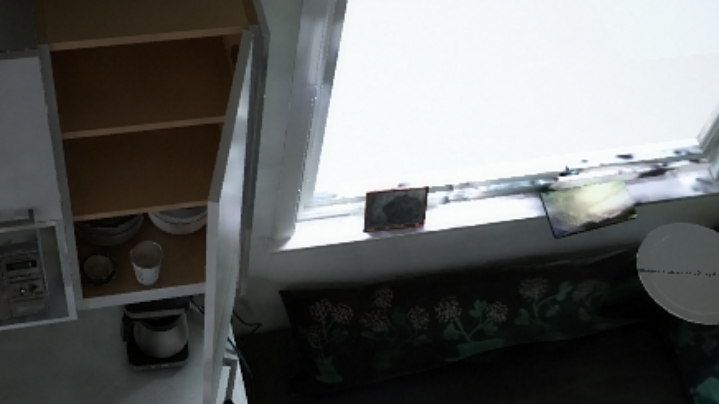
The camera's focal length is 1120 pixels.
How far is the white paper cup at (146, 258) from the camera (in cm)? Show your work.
Real size ≈ 10.6 cm
Edges: (146, 241), (146, 284)
Size in pixels = 284 - 241 = 43 px
Depth = focal length × real size / size in pixels = 1120 × 10.6 / 43 = 276.1 cm
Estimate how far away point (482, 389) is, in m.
3.676
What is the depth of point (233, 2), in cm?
205.6
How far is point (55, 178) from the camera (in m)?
2.229
